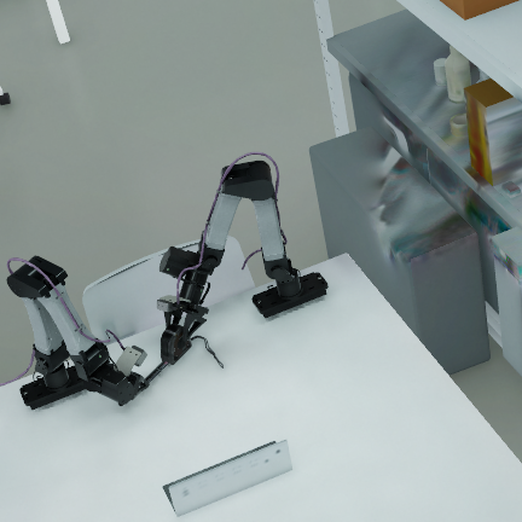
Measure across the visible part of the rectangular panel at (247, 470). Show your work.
Real span ≈ 29.4 cm
Endpoints: (172, 502), (289, 454)
Span in the image = √((289 - 172)² + (502 - 454)²) = 126 px
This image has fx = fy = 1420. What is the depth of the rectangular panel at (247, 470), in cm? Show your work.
Distance from the camera = focal length · real span / span in the image = 1420 · 29.4 / 126 = 331.3 cm
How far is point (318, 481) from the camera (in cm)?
328.9
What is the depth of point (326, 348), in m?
3.647
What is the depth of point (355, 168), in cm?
462.4
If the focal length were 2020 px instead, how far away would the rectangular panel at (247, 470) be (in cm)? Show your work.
Distance from the camera = focal length · real span / span in the image = 2020 · 29.4 / 126 = 471.3 cm
